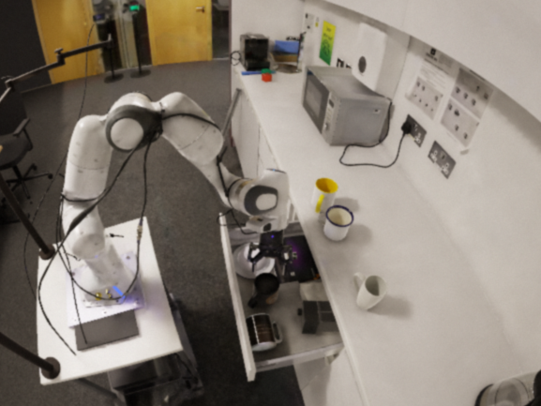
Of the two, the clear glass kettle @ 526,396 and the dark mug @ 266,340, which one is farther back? My answer is the dark mug.
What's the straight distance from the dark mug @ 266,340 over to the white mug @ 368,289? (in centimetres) Roughly 34 cm.
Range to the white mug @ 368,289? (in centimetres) 81 cm.
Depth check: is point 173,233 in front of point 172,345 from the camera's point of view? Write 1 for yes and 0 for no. 0
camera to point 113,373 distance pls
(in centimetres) Roughly 117 cm from the viewpoint.
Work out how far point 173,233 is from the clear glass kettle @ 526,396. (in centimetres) My estimate is 213 cm.
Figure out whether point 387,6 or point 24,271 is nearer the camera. Point 387,6.
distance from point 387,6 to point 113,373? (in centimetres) Straight line: 195 cm.
